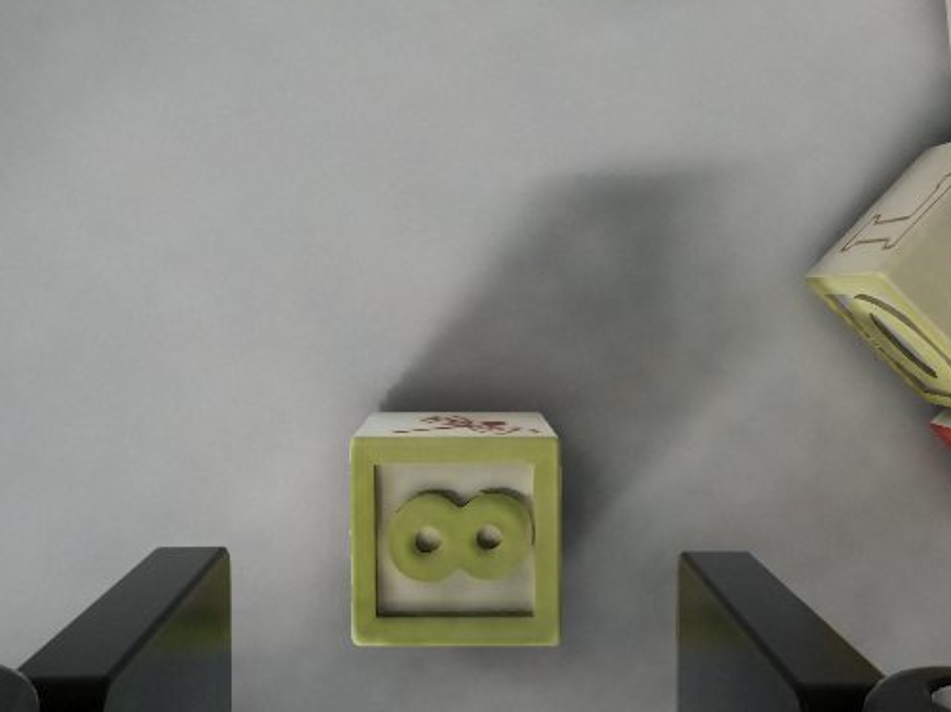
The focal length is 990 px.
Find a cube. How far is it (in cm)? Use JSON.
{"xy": [488, 483], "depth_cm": 14.1}
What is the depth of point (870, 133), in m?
0.169
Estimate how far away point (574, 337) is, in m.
0.170
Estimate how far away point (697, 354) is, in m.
0.170
